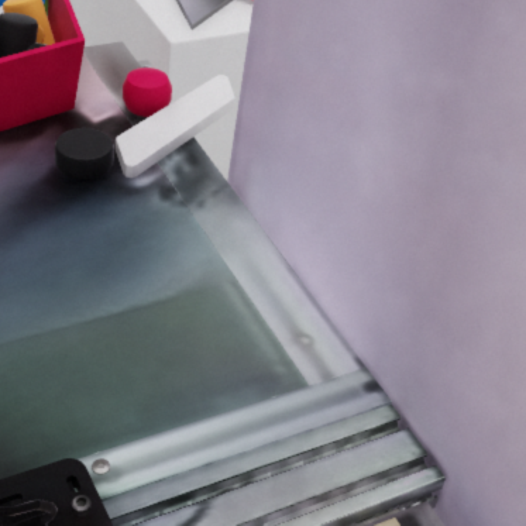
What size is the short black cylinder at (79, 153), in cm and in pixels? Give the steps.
Real size ≈ 4.5 cm
Edge pixels: (54, 153), (113, 153)
Size in pixels = 113 − 54 = 59 px
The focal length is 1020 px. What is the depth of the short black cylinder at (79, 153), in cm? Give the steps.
Distance = focal length × real size / size in pixels = 1020 × 4.5 / 59 = 77.8 cm
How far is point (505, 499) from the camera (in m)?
0.55
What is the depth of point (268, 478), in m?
0.59
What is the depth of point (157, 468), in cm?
58.4
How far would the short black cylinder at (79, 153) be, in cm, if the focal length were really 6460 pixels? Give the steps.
Distance = focal length × real size / size in pixels = 6460 × 4.5 / 59 = 492.7 cm
